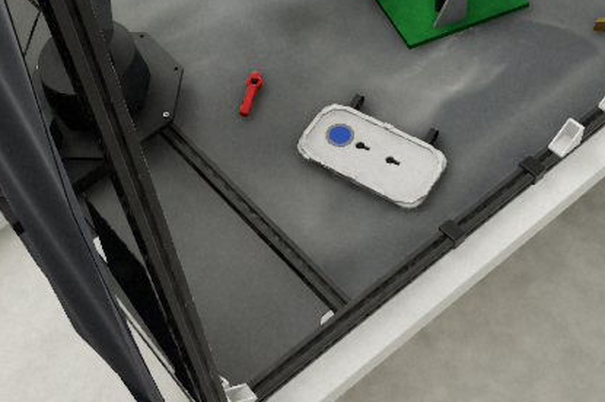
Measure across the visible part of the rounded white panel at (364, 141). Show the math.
True span ≈ 16.5 cm
Endpoints: (316, 116), (438, 179)
Apparent span = sqrt((438 - 316)^2 + (179 - 116)^2) = 137 px
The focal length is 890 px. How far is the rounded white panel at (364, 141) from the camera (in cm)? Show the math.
Distance from the camera = focal length * true span / apparent span = 890 * 16.5 / 137 = 107.2 cm
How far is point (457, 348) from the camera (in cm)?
165.7
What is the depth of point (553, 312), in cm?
166.8
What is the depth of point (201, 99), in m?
1.17
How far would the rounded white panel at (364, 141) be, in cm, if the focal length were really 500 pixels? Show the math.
Distance from the camera = focal length * true span / apparent span = 500 * 16.5 / 137 = 60.2 cm
